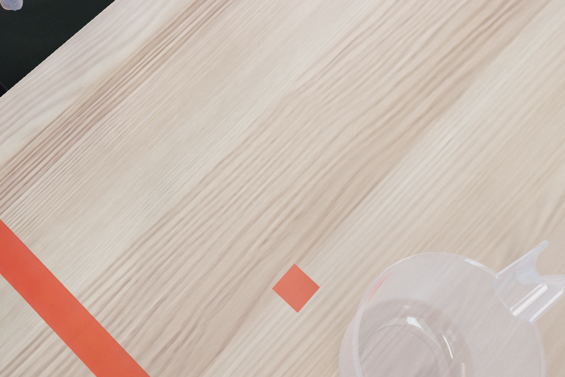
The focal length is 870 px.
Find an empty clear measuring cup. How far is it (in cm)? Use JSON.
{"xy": [409, 346], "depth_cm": 49.1}
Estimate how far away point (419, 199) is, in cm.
52.7
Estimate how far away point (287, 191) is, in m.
0.52
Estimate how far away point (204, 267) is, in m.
0.50
